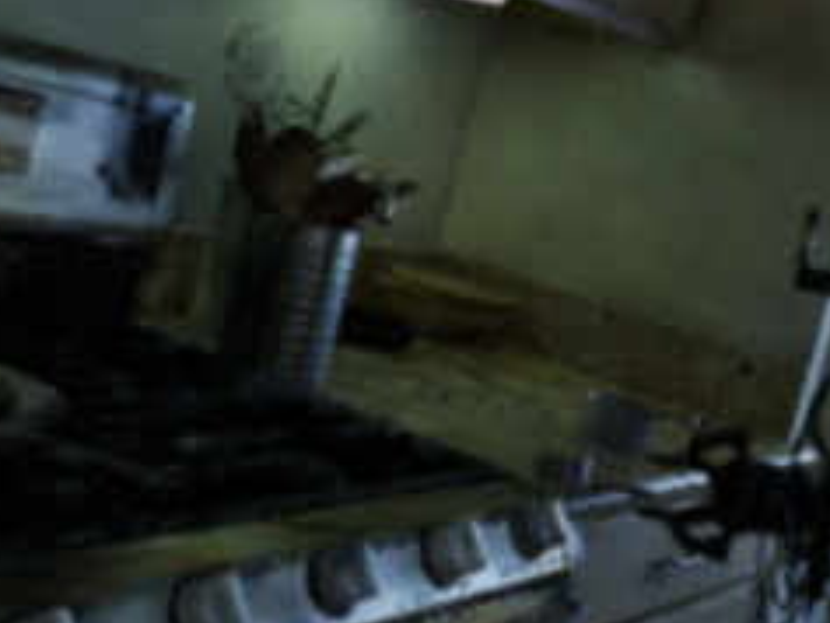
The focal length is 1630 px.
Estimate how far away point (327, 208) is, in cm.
177.7
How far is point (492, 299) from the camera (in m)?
2.25
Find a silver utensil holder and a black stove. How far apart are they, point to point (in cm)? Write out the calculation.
Silver utensil holder: at (337, 243), depth ≈ 169.0 cm
Black stove: at (211, 383), depth ≈ 153.4 cm
Offset in the image plane ≈ 15.8 cm
Depth offset = 169.0 - 153.4 = 15.6 cm
Straight-line distance = √(offset in the image plane² + depth offset²) = √(15.8² + 15.6²) = 22.2 cm
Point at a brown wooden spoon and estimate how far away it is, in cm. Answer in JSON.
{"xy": [302, 162], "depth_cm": 173.8}
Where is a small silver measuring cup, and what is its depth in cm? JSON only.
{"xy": [551, 460], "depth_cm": 161.1}
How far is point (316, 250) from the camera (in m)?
1.68
